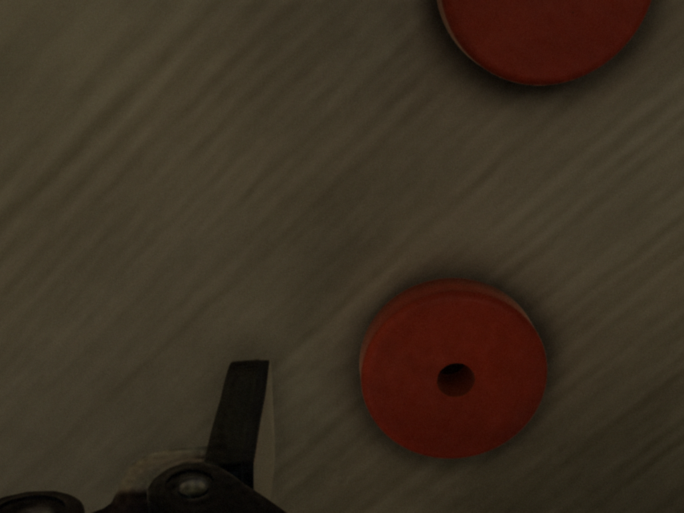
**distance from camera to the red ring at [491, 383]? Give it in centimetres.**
17.0

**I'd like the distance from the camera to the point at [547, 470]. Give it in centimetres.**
18.8

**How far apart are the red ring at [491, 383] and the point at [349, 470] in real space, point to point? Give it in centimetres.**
3.9

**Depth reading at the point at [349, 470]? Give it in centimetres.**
18.7

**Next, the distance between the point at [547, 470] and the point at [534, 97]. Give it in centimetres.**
8.2

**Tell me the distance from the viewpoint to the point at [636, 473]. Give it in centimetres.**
18.9

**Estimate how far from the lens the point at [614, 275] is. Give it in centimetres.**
17.4

